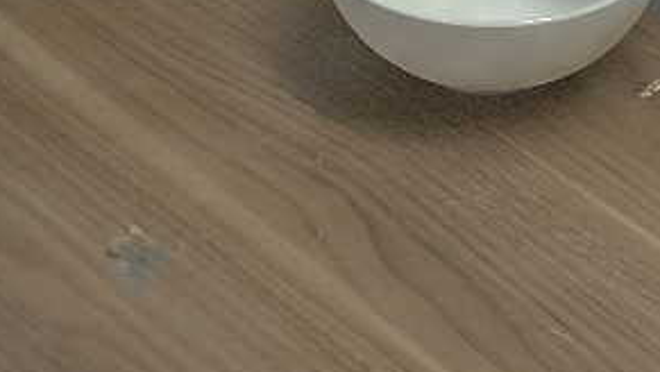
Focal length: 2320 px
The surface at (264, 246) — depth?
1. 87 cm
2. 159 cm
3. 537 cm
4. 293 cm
1. 87 cm
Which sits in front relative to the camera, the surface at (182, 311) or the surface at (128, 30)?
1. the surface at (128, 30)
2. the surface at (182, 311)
2. the surface at (182, 311)
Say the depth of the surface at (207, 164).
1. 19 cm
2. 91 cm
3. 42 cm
2. 91 cm
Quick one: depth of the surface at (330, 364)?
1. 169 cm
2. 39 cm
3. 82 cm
3. 82 cm
